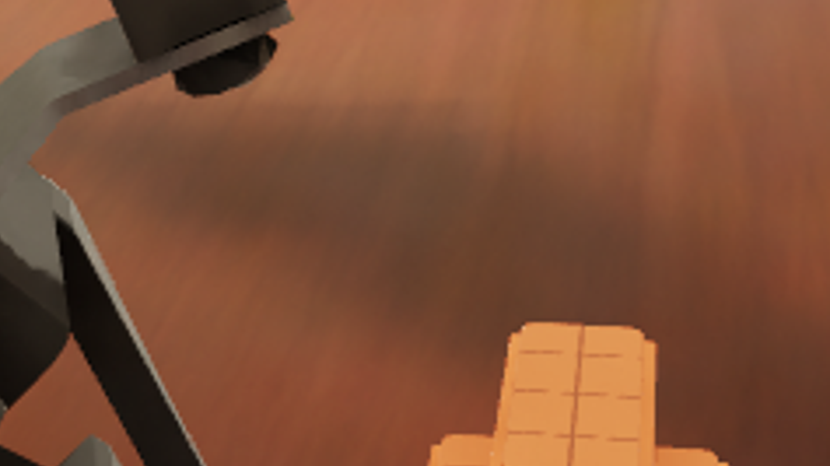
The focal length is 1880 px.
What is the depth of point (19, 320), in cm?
30.0
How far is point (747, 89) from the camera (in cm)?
69.3
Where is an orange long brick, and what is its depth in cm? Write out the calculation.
Location: (551, 418)
Edges: (491, 453), (654, 459)
Size in the image = sqrt((654 - 491)**2 + (459 - 453)**2) = 163 px
Physical size ~ 3.2 cm
Depth = focal length * physical size / size in the image = 1880 * 3.2 / 163 = 36.9 cm
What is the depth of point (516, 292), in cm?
55.9
